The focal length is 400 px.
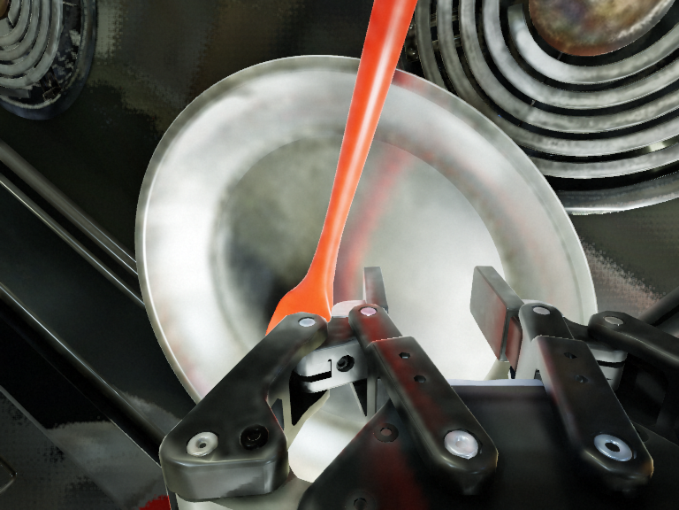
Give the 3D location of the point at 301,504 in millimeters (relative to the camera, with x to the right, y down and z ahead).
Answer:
(-7, 42, 68)

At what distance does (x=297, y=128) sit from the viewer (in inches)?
10.51

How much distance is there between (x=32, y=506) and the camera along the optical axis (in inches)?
9.62

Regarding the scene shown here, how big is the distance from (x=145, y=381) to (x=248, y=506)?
327mm

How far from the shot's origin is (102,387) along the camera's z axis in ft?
1.101

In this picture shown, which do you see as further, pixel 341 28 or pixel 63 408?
pixel 63 408

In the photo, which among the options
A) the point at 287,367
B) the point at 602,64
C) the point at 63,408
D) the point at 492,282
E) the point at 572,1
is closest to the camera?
the point at 287,367

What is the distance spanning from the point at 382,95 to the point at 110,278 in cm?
35.4

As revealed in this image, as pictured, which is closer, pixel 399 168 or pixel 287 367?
pixel 287 367

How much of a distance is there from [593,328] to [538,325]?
0.055 ft

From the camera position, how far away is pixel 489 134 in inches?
7.23

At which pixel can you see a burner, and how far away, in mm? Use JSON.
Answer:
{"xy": [587, 21], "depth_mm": 192}

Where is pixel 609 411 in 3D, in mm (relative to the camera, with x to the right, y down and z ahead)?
(52, 30, 76)

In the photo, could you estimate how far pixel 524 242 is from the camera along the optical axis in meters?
0.223

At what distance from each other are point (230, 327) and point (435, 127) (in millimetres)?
244

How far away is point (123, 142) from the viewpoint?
0.363 m

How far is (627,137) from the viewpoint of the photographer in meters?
0.201

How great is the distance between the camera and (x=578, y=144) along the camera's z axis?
21.0 centimetres

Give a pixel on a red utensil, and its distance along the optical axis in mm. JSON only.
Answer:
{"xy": [369, 78], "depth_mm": 180}
